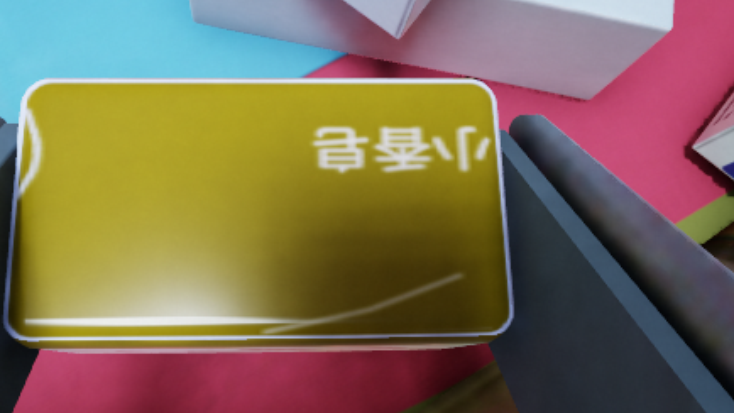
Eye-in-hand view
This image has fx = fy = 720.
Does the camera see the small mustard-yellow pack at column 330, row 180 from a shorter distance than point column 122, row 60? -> yes
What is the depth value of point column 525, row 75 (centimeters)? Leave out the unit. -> 14.7
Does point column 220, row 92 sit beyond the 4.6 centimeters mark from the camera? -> yes
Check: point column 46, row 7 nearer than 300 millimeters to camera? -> yes
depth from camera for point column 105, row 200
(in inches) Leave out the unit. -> 2.5
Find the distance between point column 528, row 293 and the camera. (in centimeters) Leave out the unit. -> 6.5
